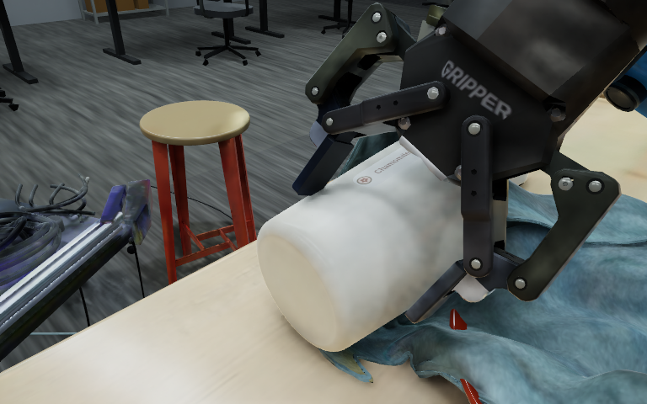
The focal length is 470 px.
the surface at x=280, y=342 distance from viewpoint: 0.280 m
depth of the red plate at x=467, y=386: 0.226 m
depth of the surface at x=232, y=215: 1.530 m
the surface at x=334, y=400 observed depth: 0.247 m
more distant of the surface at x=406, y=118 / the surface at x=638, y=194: the surface at x=638, y=194
